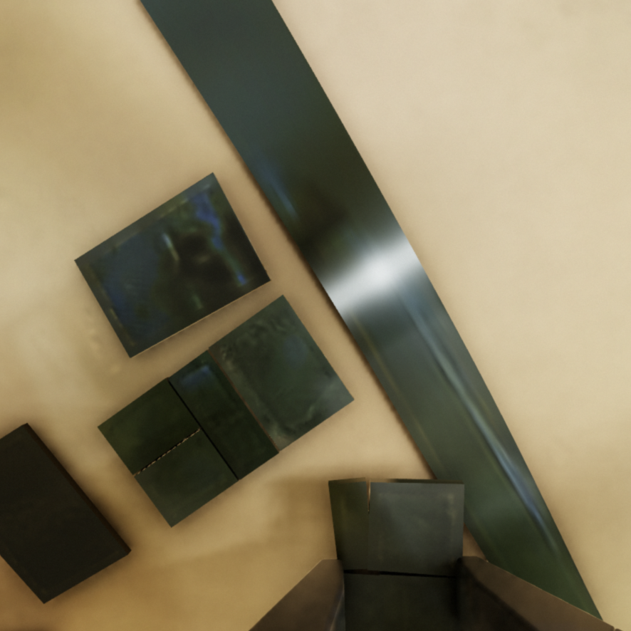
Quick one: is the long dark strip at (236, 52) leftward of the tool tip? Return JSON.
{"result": true}
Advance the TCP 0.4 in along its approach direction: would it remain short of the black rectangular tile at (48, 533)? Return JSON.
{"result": true}
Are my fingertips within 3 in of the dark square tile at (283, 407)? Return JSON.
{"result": true}
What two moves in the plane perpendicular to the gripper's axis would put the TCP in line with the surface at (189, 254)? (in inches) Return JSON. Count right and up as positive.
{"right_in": -1.7, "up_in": 2.5}
